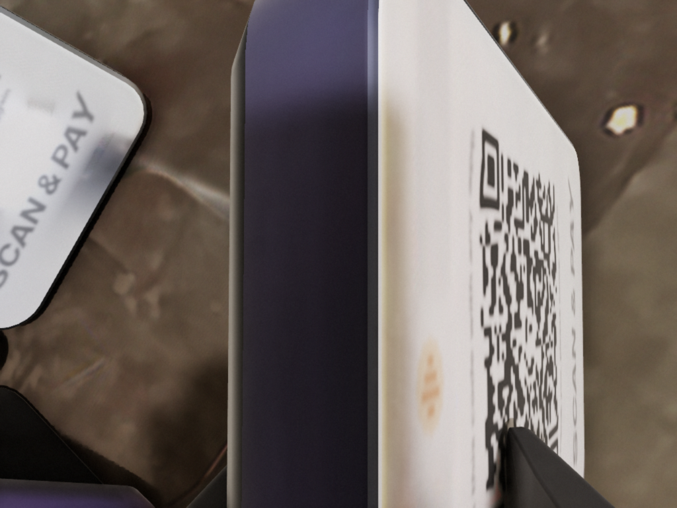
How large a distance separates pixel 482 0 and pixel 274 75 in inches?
6.57

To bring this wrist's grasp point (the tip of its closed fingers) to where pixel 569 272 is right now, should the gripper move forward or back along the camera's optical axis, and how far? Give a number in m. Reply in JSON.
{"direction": "forward", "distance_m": 0.064}

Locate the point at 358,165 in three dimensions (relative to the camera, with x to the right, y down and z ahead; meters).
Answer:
(0.002, -0.008, 0.062)

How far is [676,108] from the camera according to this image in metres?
0.197

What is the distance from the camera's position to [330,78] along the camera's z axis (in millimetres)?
64

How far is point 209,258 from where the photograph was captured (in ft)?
0.771

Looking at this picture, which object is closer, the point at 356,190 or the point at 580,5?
the point at 356,190

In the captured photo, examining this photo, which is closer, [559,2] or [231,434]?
[231,434]

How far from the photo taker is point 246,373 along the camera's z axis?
69 millimetres

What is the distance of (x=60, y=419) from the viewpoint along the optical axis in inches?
9.77

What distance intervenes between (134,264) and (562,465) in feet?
0.619

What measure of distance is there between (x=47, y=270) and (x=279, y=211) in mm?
198

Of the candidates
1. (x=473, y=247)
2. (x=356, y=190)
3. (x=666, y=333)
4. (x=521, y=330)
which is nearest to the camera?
(x=356, y=190)

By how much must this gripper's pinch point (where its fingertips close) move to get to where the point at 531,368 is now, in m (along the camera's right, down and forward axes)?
(0.027, -0.011, 0.018)

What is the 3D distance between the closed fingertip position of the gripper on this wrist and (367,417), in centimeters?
5.1

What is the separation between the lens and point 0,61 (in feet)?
0.650

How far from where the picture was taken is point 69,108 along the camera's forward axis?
217 mm

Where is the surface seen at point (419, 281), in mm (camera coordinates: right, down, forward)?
(9, 3, 71)

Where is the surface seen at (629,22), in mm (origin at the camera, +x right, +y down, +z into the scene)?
(88, -70, 201)

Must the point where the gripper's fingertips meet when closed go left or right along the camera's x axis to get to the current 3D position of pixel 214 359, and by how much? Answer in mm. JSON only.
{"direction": "left", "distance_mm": 52}

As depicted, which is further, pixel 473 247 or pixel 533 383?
pixel 533 383

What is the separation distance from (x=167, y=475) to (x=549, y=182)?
168mm

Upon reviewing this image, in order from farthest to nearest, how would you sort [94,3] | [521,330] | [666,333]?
[94,3] > [666,333] > [521,330]

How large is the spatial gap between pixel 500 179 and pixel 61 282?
0.645 feet

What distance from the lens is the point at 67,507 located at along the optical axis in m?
0.195

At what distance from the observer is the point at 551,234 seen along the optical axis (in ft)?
0.482

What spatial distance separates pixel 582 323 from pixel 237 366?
6.05 inches
